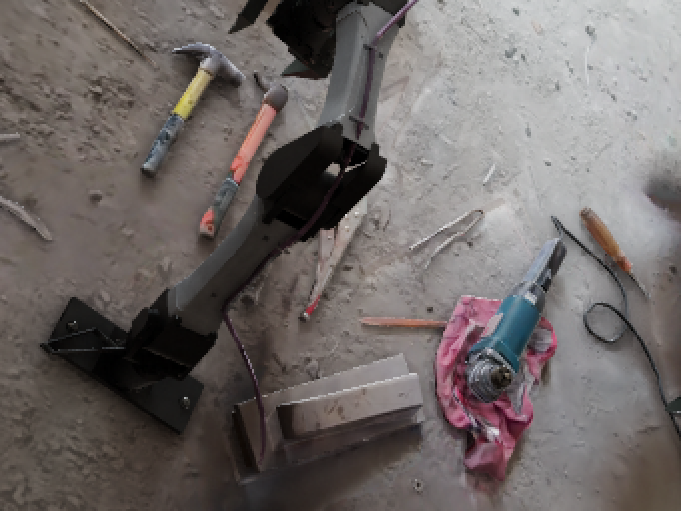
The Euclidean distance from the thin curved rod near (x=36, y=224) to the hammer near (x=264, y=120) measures 0.39 m.
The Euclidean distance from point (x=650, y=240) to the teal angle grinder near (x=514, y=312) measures 0.43 m.
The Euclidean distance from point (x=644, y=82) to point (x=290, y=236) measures 1.16 m.
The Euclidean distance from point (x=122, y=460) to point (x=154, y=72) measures 0.53 m.
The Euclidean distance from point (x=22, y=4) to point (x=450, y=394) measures 0.80 m.
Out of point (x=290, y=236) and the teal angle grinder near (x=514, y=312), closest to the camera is point (x=290, y=236).
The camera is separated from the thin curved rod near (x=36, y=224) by 2.03 m.
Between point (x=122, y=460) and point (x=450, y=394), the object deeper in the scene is point (x=450, y=394).
